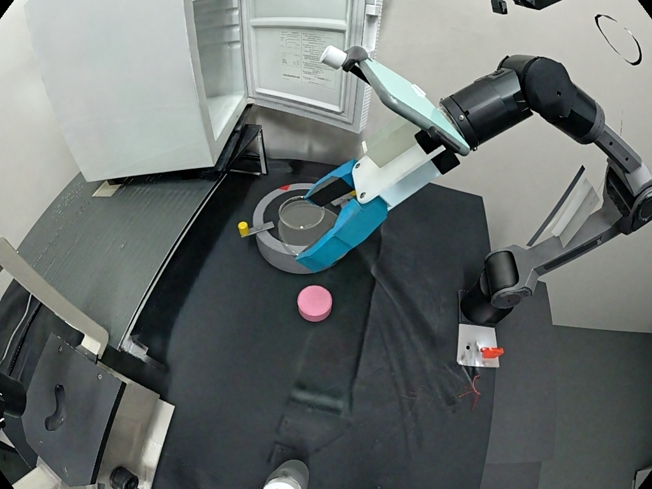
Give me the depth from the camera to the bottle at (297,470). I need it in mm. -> Looks like 250 mm.
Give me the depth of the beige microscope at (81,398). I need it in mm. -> Looks like 207 mm.
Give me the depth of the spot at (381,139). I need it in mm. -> Looks like 230 mm.
